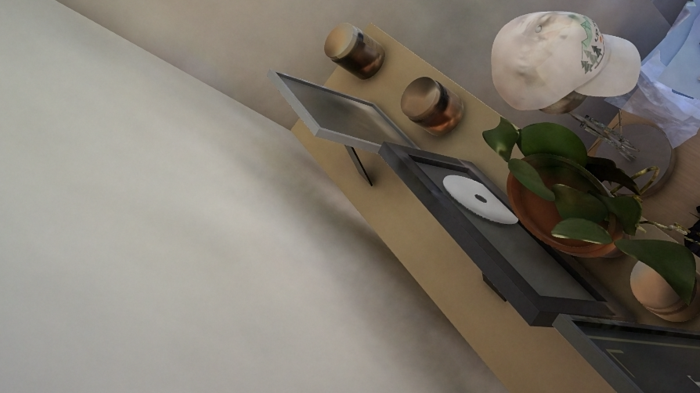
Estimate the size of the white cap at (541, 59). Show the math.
True size ~ 25.5 cm
Edge pixels: (491, 68), (633, 44)
Size in the image = sqrt((633 - 491)**2 + (68 - 44)**2) = 144 px
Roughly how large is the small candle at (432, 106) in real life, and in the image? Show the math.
True size ~ 9.1 cm
Edge pixels: (405, 88), (458, 123)
Size in the image = sqrt((458 - 405)**2 + (123 - 88)**2) = 64 px
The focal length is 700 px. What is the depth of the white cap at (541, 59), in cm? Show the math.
Depth = focal length * true size / size in the image = 700 * 25.5 / 144 = 124.0 cm
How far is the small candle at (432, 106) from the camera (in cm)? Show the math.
Depth = focal length * true size / size in the image = 700 * 9.1 / 64 = 99.5 cm
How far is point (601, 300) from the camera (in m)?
0.733
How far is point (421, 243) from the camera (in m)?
0.967
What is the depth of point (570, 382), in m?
0.748
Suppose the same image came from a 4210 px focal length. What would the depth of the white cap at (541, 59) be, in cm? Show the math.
Depth = focal length * true size / size in the image = 4210 * 25.5 / 144 = 745.5 cm
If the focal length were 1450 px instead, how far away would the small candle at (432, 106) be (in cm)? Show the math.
Depth = focal length * true size / size in the image = 1450 * 9.1 / 64 = 206.2 cm
